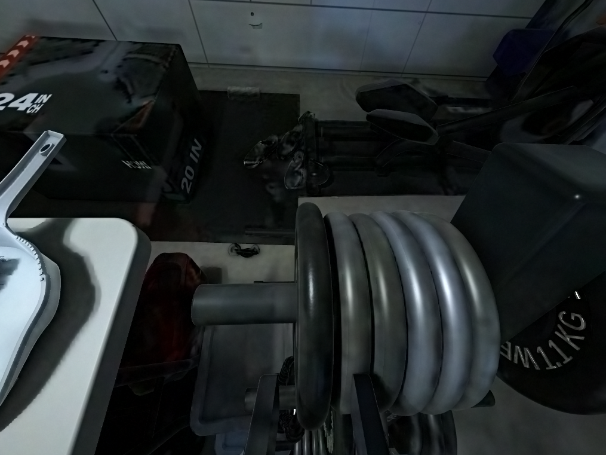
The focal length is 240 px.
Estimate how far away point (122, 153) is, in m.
0.985
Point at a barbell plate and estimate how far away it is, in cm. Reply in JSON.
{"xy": [316, 275], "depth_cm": 10.3}
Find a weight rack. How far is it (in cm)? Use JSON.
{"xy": [560, 199], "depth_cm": 9.1}
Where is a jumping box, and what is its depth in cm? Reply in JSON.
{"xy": [139, 122], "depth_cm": 93.0}
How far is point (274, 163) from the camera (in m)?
1.514
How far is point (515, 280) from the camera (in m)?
0.115
